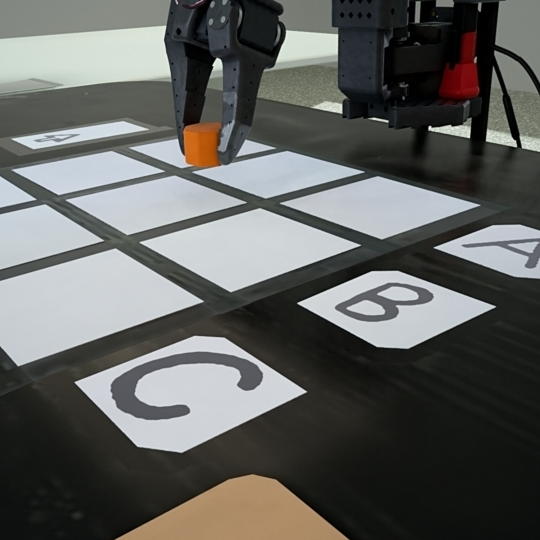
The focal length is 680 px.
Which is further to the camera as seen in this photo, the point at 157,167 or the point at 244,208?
the point at 157,167

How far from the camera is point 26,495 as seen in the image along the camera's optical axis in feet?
0.647

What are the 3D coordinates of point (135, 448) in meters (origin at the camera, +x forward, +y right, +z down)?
(0.215, -0.043, 0.057)

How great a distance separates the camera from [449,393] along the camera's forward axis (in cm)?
23.9

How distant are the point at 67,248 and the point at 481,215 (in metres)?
0.240

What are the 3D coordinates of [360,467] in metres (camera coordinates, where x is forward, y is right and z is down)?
(0.205, 0.027, 0.059)

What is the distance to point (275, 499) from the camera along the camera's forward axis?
0.188 metres

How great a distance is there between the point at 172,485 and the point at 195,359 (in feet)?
0.228

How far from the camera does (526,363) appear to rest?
0.256 meters

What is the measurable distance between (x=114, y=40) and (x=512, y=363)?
4.611 feet

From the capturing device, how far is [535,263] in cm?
34.0

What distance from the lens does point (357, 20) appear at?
0.499 metres

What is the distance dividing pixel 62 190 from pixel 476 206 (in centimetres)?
27.6

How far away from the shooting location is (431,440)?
216 mm

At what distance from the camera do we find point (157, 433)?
22.2 cm

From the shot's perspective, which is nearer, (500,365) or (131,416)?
(131,416)

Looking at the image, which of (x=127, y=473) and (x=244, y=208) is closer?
(x=127, y=473)
